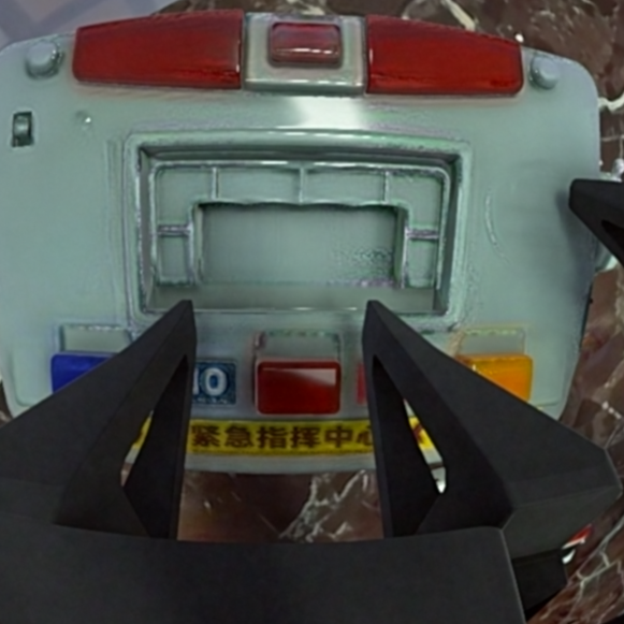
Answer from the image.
Q1. How far forward is the point at (10, 80), measured from the fingertips along where the gripper points?
A1. 5.7 centimeters

Q2. Under 10 centimeters from my fingertips to the point at (159, 236)? (Y/N)
A2. Y

Q3. What is the distance between the camera and the point at (555, 226)?
A3. 14.6 centimeters

Q4. With a tolerance of 5 centimeters, is the gripper pointed at the point at (10, 80)? (Y/N)
A4. N

